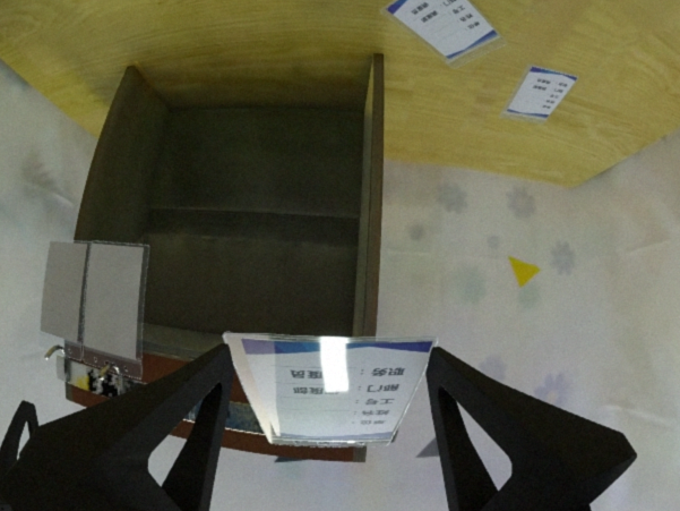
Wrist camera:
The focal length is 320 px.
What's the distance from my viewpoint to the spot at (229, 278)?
~15.5 inches.
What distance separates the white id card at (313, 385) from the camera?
~4.8 inches.
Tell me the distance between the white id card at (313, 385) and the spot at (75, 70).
~19.5 inches.
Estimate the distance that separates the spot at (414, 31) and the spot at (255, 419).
~15.6 inches.
